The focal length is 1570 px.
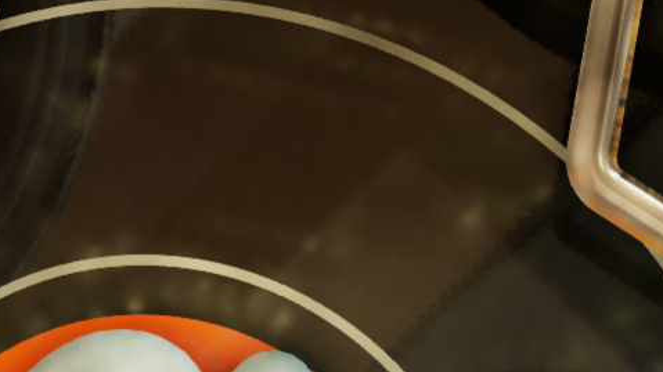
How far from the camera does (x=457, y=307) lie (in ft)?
0.441

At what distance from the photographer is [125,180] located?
0.139 m

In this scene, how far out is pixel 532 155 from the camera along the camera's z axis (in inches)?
5.30

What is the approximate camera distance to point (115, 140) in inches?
5.48

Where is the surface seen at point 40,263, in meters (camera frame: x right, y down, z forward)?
(-0.026, 0.007, 0.139)

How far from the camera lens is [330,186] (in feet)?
0.448

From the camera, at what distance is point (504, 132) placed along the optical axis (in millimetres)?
135

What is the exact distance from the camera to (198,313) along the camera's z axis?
137 millimetres

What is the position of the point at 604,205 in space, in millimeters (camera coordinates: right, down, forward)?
(17, 1, 101)

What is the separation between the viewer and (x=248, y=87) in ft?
0.453

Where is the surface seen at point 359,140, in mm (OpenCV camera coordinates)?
(2, -4, 136)

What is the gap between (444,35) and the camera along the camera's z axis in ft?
0.447
